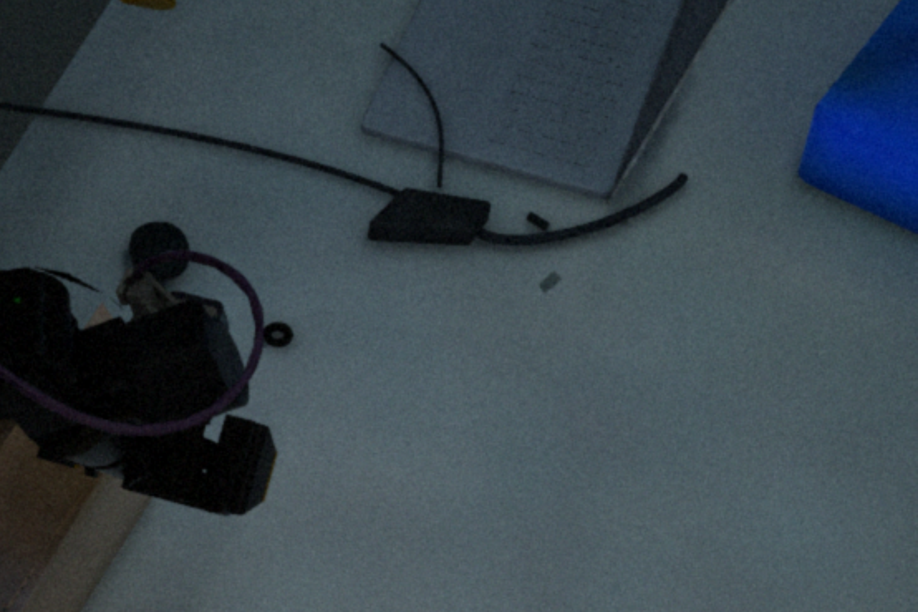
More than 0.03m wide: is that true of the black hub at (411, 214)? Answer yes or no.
Yes

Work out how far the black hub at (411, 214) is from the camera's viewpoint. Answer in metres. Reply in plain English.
About 2.11m from the camera.

